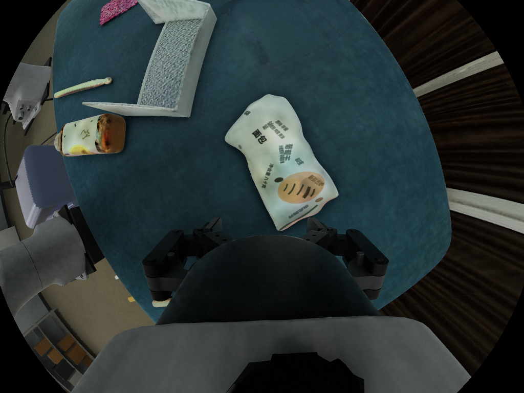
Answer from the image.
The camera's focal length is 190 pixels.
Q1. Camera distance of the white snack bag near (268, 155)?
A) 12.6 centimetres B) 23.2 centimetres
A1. B

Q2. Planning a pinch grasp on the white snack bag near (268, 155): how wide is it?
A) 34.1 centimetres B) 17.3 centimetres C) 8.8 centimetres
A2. C

